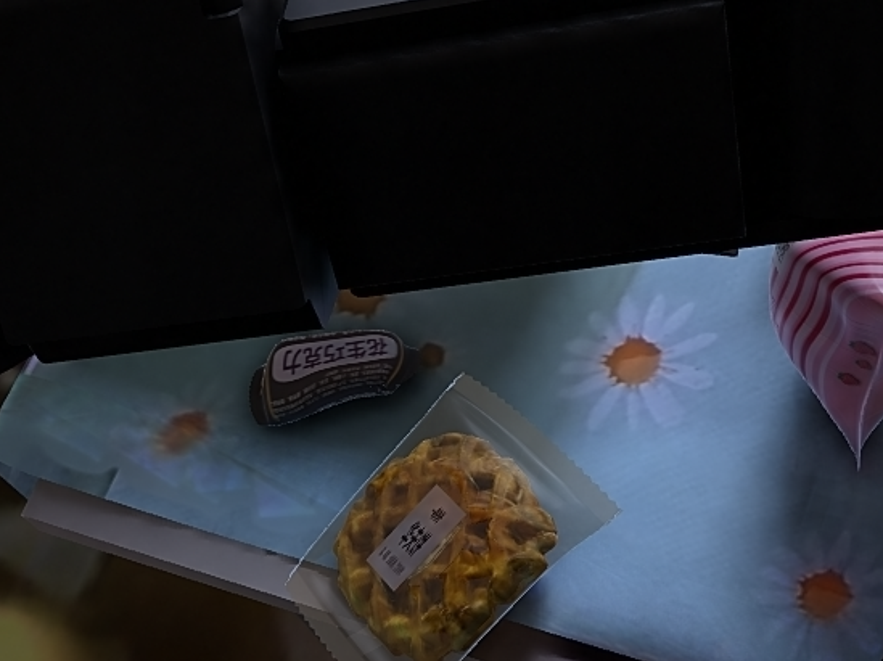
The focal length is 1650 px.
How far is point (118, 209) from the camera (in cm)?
38.7
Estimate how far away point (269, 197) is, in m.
0.379
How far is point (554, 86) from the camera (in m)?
0.369
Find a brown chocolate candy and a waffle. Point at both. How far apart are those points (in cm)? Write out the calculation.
Brown chocolate candy: at (328, 361), depth ~ 72.3 cm
Waffle: at (423, 613), depth ~ 64.4 cm
Gap in the image plane ~ 10.8 cm
Depth gap = 72.3 - 64.4 = 7.9 cm
Straight-line distance = sqrt(gap in the image plane**2 + depth gap**2) = sqrt(10.8**2 + 7.9**2) = 13.4 cm
